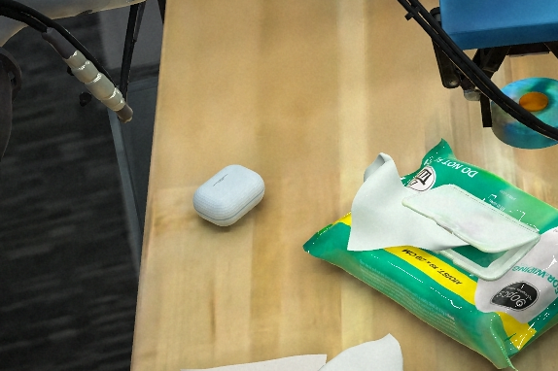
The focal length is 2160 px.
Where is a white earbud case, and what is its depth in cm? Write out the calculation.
Location: (227, 206)
Edge pixels: (202, 216), (256, 172)
Size in pixels = √((256 - 202)² + (216 - 172)²) = 70 px
Real size ≈ 6.3 cm
Depth = focal length × real size / size in pixels = 2160 × 6.3 / 70 = 194.4 cm
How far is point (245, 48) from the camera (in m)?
2.133
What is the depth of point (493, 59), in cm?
159.7
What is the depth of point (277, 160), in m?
1.996
